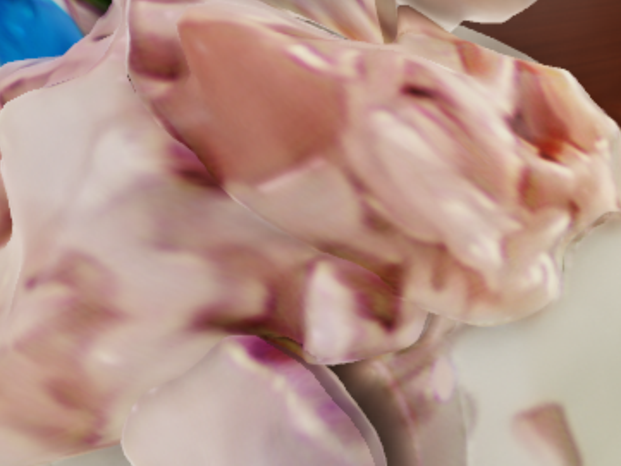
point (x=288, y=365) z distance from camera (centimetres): 8.5
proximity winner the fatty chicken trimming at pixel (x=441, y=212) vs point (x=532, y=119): fatty chicken trimming at pixel (x=441, y=212)
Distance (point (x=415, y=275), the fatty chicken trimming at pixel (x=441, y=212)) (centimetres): 1.7
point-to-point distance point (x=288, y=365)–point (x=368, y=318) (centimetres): 1.9
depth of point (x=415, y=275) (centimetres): 10.0
